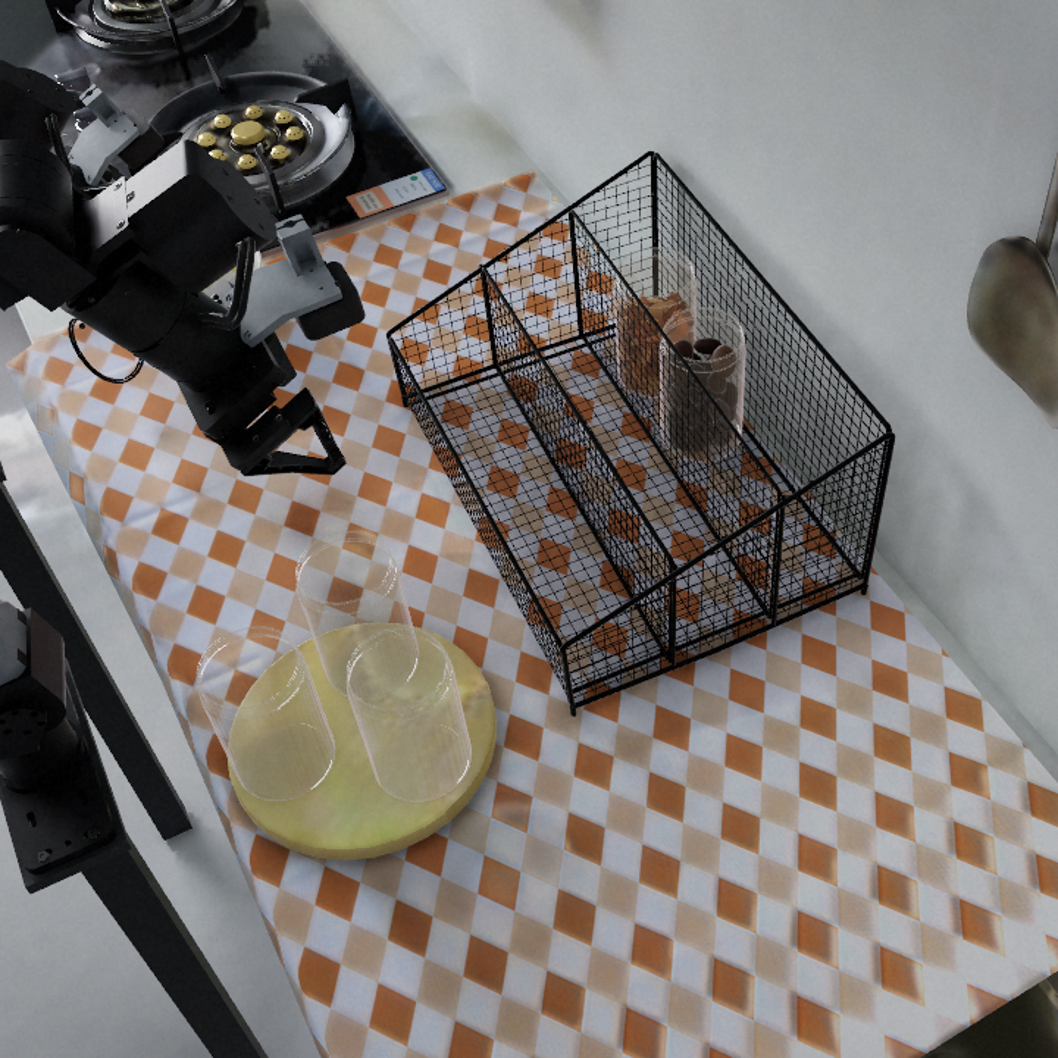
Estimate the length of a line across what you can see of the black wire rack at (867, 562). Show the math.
Physical size ≈ 34.0 cm
Edge pixels: (475, 524), (818, 339)
Size in the image = √((818 - 475)² + (524 - 339)²) = 390 px
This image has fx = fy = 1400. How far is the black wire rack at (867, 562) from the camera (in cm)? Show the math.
Depth = focal length · physical size / size in the image = 1400 · 34.0 / 390 = 122.1 cm
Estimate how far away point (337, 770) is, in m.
1.135
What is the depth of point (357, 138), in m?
1.732
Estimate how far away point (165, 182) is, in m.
0.798
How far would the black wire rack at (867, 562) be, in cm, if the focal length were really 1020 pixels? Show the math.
Depth = focal length · physical size / size in the image = 1020 · 34.0 / 390 = 88.9 cm
